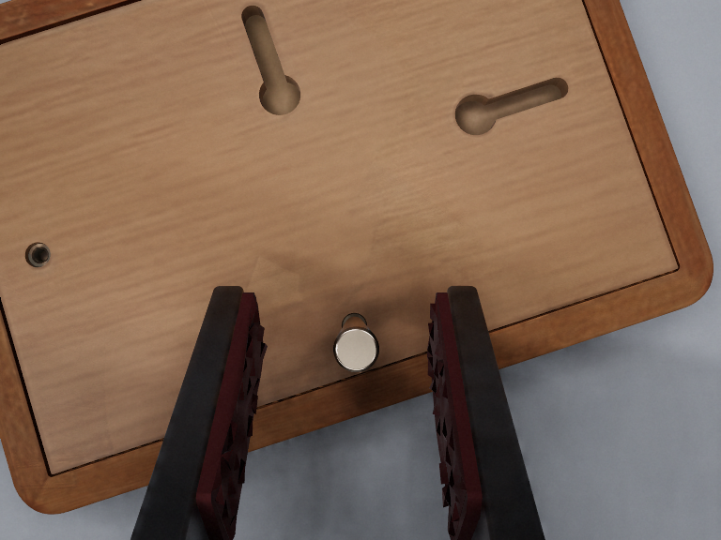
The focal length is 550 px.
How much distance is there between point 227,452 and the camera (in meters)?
0.079

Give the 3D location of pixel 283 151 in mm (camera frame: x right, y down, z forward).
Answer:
(-19, -29, 133)

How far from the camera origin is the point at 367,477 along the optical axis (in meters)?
0.150

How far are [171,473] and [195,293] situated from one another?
0.205 feet

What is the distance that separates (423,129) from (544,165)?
30 mm

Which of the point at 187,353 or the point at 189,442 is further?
the point at 187,353

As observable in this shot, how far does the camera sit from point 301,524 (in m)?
0.149

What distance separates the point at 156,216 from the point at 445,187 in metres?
0.070

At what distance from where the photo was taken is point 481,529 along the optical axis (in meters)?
0.073

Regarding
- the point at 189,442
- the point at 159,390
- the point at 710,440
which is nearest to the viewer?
the point at 189,442

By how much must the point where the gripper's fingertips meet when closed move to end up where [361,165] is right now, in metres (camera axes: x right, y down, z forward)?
(0.003, -0.035, 0.026)

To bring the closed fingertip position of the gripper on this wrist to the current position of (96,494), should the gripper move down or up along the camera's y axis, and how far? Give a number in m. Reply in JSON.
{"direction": "down", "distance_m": 0.042}

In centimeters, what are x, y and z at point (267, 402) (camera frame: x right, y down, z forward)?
(-2.2, 3.1, 13.0)

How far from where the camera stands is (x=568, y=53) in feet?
0.442

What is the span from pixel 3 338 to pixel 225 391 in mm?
78

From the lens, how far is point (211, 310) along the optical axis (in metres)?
0.097

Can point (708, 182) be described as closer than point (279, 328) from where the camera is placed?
No

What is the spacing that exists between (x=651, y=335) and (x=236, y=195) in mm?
117

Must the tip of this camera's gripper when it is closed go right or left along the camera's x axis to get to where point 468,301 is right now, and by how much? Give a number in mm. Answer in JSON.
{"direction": "right", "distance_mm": 22}

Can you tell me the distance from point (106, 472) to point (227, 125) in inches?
3.41

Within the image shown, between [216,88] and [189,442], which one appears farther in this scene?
[216,88]

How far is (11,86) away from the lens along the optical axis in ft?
0.440

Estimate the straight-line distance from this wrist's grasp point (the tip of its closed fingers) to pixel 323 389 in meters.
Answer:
0.029

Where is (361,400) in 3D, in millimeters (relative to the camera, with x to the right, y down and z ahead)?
(0, 31, 129)

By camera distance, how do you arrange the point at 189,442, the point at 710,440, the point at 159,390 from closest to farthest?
the point at 189,442, the point at 159,390, the point at 710,440

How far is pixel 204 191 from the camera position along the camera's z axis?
0.133 m

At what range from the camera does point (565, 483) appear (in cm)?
15.0
